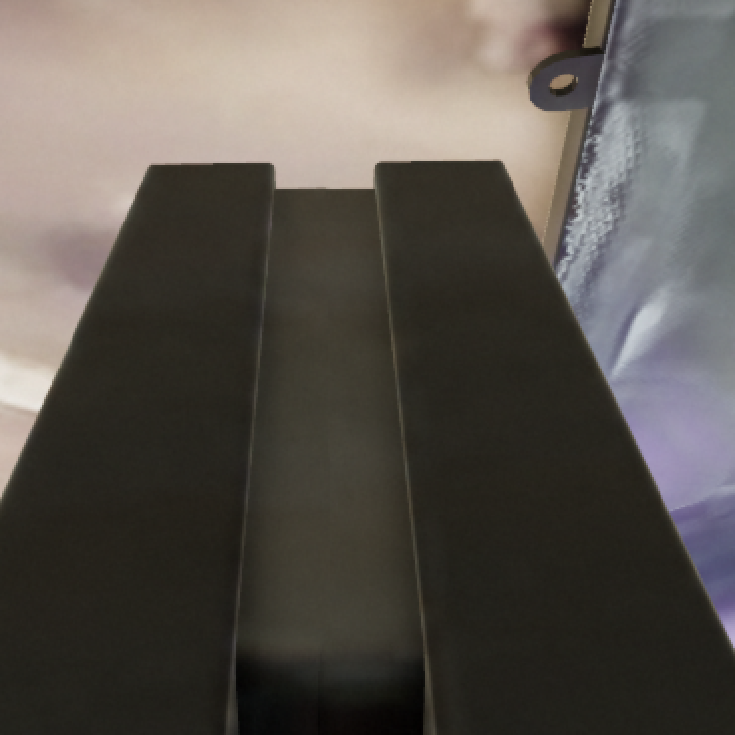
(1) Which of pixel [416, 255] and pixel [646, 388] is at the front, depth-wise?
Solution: Pixel [416, 255]
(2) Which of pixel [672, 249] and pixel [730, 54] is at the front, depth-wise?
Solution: Pixel [730, 54]
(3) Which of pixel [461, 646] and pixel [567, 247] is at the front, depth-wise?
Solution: Pixel [461, 646]
